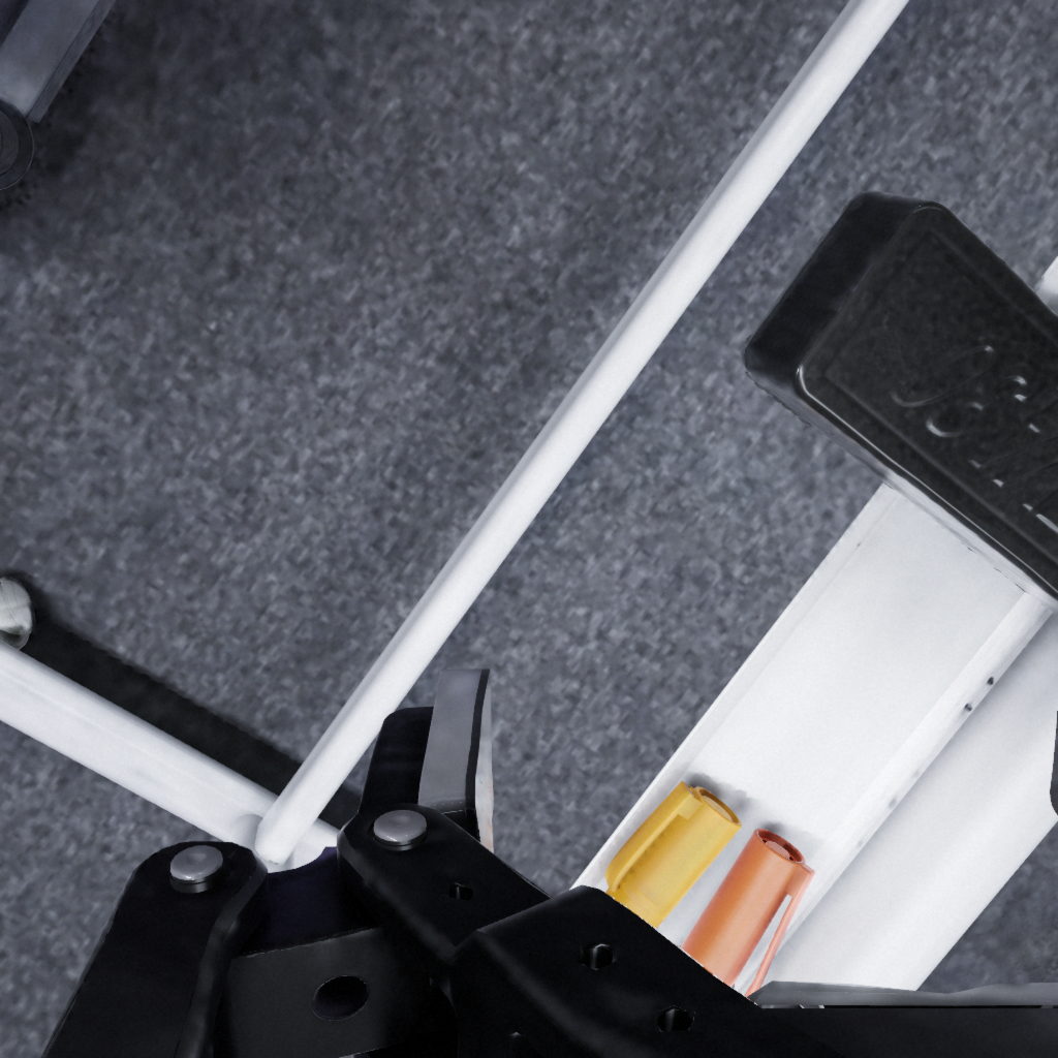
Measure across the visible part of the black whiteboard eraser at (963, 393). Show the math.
Real span: about 5.5 cm
Endpoints: (891, 488), (1038, 295)
Span in pixels = sqrt((1038 - 891)^2 + (488 - 295)^2) = 243 px
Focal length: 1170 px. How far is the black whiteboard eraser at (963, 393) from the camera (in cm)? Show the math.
Depth = focal length * real span / span in pixels = 1170 * 5.5 / 243 = 26.5 cm
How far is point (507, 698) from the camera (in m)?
1.14
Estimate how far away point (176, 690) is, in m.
1.09
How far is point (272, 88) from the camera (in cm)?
97.5
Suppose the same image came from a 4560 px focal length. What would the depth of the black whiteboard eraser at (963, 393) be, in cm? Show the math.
Depth = focal length * real span / span in pixels = 4560 * 5.5 / 243 = 103.2 cm
